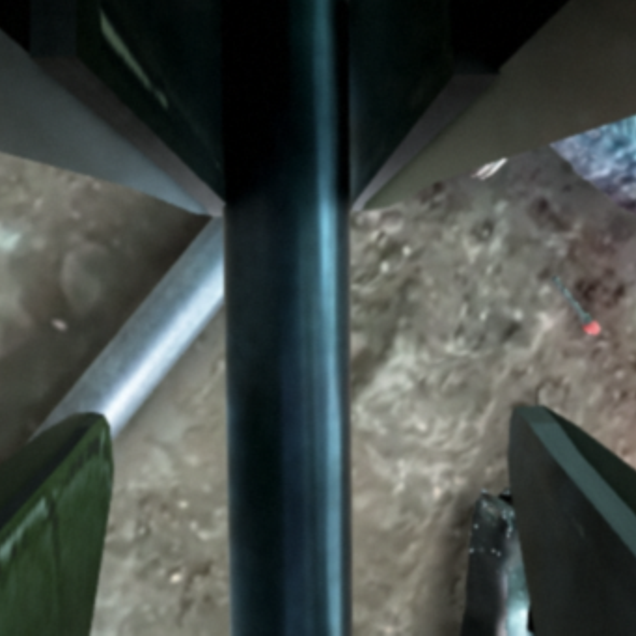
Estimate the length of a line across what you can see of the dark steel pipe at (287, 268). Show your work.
True span ≈ 1.8 cm
Edge pixels: (224, 270), (350, 268)
Span in pixels = √((350 - 224)² + (270 - 268)²) = 126 px
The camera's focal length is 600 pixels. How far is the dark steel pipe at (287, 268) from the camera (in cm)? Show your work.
Depth = focal length × true span / span in pixels = 600 × 1.8 / 126 = 8.6 cm
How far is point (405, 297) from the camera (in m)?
0.226
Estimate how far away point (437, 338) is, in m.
0.227
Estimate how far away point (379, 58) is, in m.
0.064
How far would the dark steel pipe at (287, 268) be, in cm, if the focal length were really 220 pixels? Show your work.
Depth = focal length × true span / span in pixels = 220 × 1.8 / 126 = 3.1 cm
